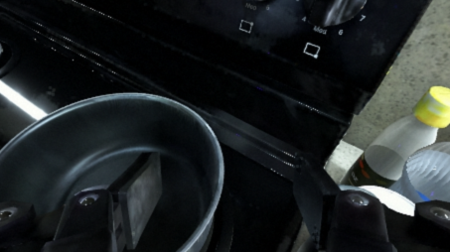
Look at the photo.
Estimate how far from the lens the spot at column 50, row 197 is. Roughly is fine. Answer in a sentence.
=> That's 27cm.
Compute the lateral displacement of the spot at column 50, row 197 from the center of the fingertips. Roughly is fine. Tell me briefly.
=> Best guess: 19cm to the left.
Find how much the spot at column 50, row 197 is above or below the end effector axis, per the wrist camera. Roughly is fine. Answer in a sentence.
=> I'd say 10cm down.
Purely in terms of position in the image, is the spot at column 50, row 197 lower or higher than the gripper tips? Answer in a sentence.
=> In the image, the spot at column 50, row 197 appears lower than the gripper tips.
